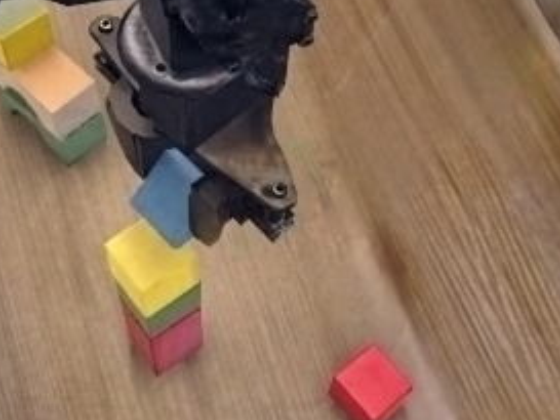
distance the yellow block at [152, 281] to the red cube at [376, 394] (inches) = 5.6
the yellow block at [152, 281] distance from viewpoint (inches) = 16.5
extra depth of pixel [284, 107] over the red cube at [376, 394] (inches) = 4.2
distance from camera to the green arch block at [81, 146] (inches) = 22.4
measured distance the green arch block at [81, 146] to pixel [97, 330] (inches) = 4.2
